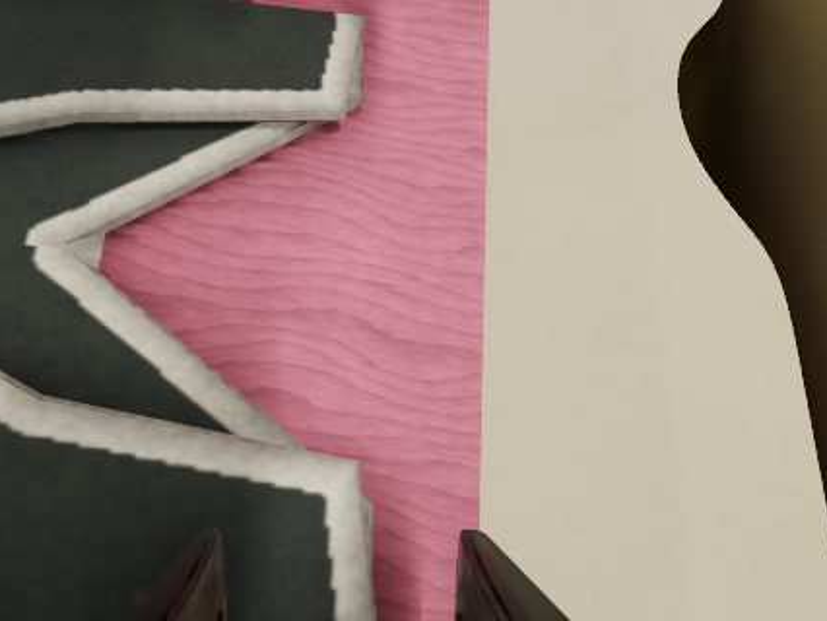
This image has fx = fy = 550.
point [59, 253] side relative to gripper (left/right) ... left
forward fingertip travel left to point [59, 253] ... 2.0 in
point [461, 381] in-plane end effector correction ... right by 1.2 in; up by 0.4 in
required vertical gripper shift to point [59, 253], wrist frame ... up by 1.6 in
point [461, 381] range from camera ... 5.2 in
